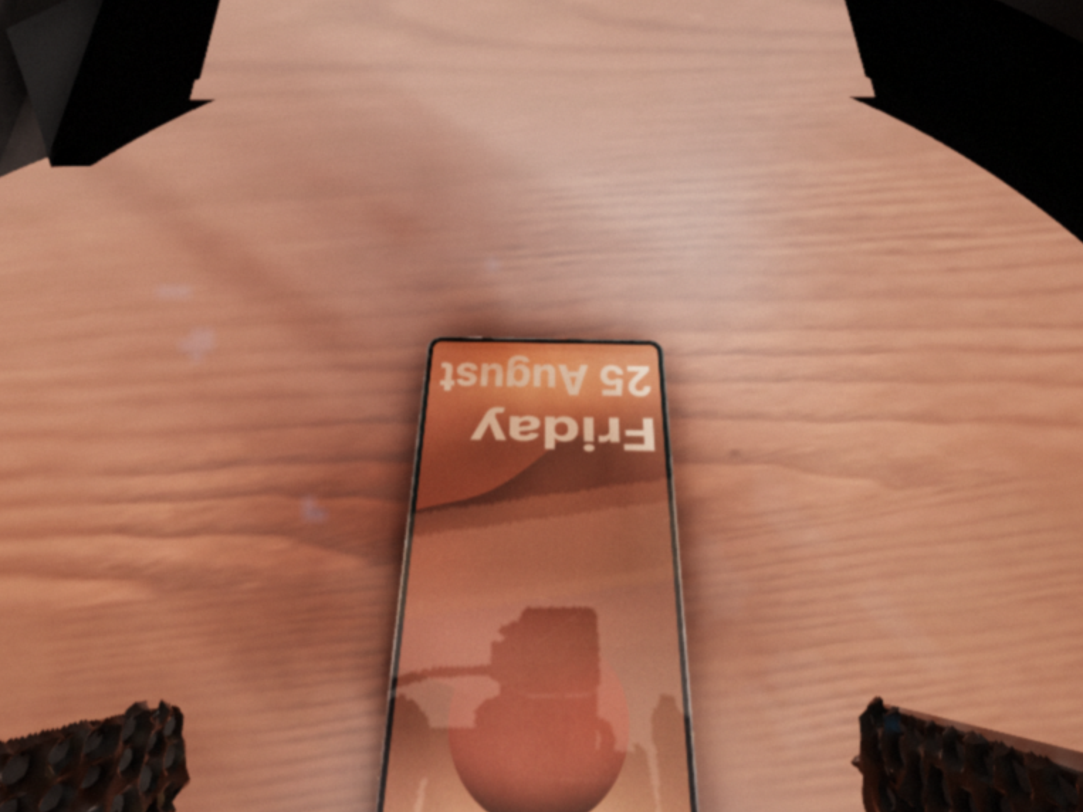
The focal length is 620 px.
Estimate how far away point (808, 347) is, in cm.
21.2
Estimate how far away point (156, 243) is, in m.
0.230
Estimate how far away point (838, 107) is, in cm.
26.0
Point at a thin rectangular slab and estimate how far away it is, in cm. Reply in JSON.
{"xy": [581, 748], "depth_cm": 15.2}
